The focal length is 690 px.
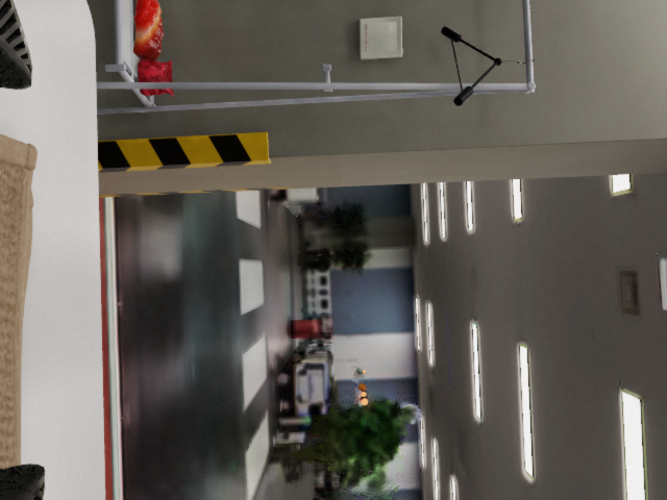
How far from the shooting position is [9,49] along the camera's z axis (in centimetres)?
15.5

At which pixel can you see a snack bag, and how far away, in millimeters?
(148, 10), 1896 millimeters

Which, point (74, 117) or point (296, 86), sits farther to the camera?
point (296, 86)

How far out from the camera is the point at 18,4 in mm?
477

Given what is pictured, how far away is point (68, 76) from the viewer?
0.56 meters

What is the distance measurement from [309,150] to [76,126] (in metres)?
1.56

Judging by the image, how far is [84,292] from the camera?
1.898 ft

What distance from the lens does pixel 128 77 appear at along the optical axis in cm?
183.1

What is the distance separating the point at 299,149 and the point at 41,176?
1632 mm

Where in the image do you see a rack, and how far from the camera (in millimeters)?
(123,18), 1813 millimeters

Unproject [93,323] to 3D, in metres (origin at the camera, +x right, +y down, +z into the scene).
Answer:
(-0.208, 0.064, 0.595)

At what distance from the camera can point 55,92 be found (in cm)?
53.4

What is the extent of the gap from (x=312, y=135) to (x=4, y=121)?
1687 millimetres

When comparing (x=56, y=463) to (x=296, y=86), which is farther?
(x=296, y=86)

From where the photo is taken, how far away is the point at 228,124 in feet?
6.95

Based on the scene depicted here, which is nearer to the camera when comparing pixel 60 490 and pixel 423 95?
pixel 60 490

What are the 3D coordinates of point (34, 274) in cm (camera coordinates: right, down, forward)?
(-21.2, 1.7, 48.8)

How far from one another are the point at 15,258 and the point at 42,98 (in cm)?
14.2

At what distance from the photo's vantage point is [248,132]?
2.12 metres
